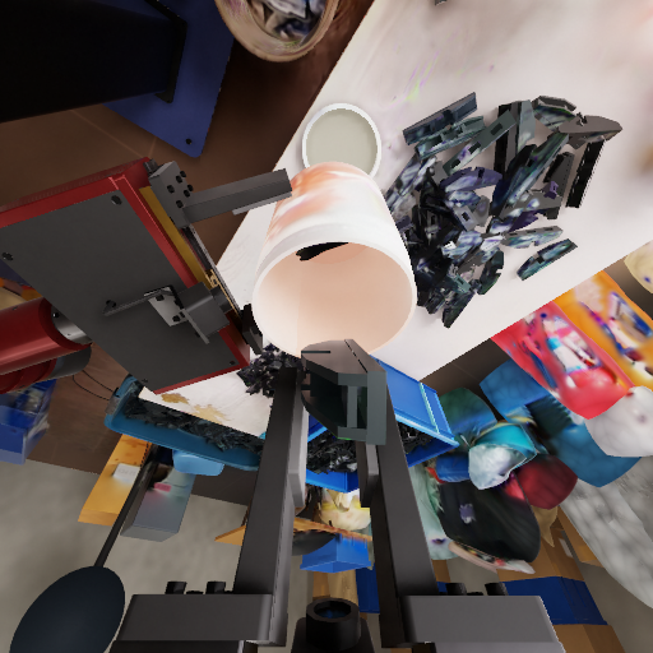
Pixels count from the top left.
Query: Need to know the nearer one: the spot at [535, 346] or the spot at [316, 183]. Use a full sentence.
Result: Of the spot at [535, 346] and the spot at [316, 183], the camera is closer to the spot at [316, 183].
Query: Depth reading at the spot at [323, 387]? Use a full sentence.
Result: Looking through the camera, the spot at [323, 387] is about 80mm away.
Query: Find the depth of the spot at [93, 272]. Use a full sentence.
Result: The spot at [93, 272] sits 165mm from the camera.
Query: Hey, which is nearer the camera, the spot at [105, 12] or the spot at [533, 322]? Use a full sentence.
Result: Measured from the camera, the closer of the spot at [105, 12] and the spot at [533, 322] is the spot at [105, 12].
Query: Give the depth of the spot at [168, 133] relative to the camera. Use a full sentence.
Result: Seen from the camera, the spot at [168, 133] lies at a depth of 918mm.
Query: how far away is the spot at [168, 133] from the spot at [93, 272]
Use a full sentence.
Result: The spot at [168, 133] lies at a distance from the spot at [93, 272] of about 1023mm.
